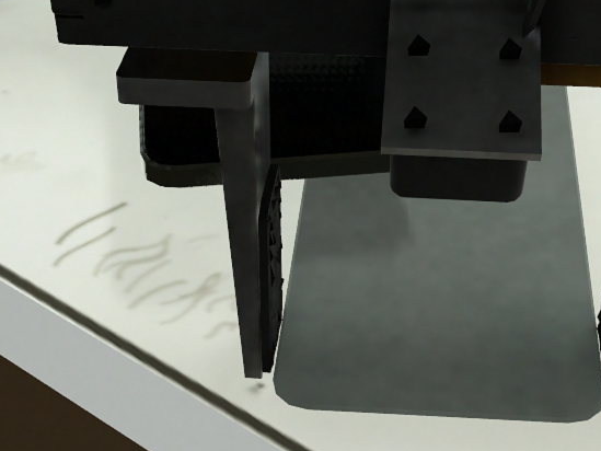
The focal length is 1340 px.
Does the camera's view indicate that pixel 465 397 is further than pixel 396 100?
Yes

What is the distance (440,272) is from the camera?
339 mm

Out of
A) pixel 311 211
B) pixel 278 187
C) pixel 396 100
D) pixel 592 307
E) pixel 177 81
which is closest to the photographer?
pixel 396 100

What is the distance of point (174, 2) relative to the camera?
0.826ft

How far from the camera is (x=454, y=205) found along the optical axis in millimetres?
362

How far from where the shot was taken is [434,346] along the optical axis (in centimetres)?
31.7

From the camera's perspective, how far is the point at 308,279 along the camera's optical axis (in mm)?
338

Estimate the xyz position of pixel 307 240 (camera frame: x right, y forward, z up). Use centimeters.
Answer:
(0.2, 35.1, -0.4)

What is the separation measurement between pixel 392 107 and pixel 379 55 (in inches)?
1.03

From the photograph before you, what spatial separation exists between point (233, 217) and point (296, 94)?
75 millimetres

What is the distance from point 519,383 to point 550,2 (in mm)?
99

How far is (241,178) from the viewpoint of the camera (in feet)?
0.928

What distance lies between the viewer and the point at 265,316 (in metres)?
0.303

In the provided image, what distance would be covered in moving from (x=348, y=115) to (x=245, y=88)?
8.5 cm

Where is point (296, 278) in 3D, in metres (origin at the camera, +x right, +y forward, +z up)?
(-0.001, 0.338, -0.013)

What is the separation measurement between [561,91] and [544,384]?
130 mm

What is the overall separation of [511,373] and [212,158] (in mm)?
90

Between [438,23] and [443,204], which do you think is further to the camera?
[443,204]

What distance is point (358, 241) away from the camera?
0.350 metres

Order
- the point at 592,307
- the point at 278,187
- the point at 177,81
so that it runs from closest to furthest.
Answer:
1. the point at 177,81
2. the point at 278,187
3. the point at 592,307

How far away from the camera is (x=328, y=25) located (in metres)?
0.251

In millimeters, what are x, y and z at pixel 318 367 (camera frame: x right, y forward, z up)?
(4, 312, -33)

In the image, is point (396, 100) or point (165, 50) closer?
point (396, 100)
